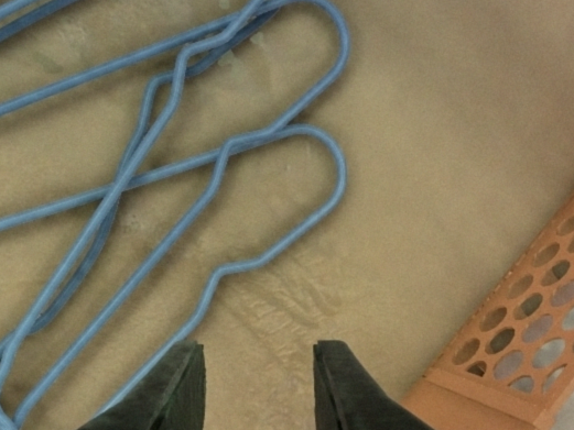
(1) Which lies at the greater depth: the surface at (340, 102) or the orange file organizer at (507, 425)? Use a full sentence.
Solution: Out of the surface at (340, 102) and the orange file organizer at (507, 425), the one further from the camera is the surface at (340, 102).
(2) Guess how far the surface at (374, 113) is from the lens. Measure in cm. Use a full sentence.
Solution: From the viewpoint of this photo, the surface at (374, 113) is 35.8 cm away.
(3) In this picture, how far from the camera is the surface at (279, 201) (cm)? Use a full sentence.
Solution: Relative to the camera, the surface at (279, 201) sits at a depth of 34.5 cm.
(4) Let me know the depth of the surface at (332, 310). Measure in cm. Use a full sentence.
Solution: The depth of the surface at (332, 310) is 35.2 cm.
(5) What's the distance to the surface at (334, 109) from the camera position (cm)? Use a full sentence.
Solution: From where the picture was taken, the surface at (334, 109) is about 35.3 cm away.
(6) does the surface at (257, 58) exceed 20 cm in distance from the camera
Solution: Yes
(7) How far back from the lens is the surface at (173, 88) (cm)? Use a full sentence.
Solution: Looking through the camera, the surface at (173, 88) is about 31.3 cm away.
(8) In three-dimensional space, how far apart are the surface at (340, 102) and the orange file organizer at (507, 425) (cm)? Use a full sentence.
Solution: The direct distance between the surface at (340, 102) and the orange file organizer at (507, 425) works out to 15.4 cm.
